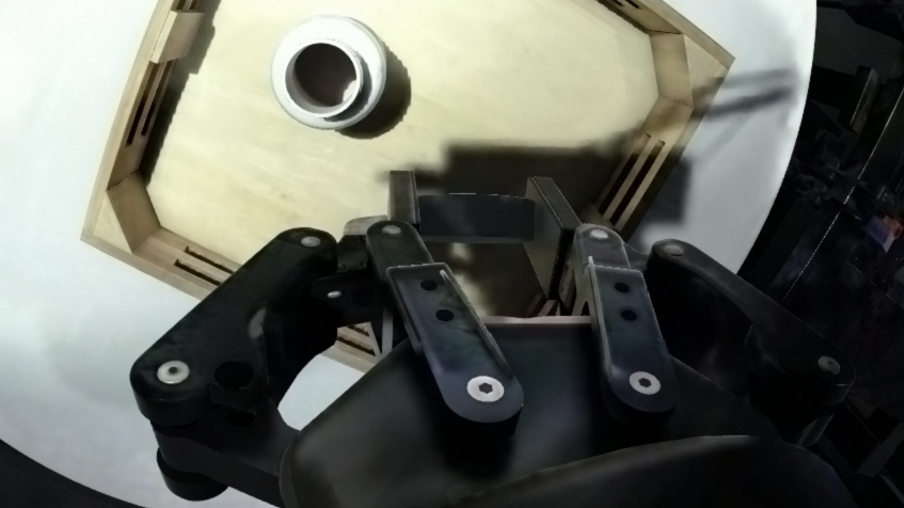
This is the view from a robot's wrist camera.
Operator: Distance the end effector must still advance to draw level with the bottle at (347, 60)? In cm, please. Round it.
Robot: Roughly 17 centimetres ahead of the tips.
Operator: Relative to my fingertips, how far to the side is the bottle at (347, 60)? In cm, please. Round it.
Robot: Just about 5 centimetres left.
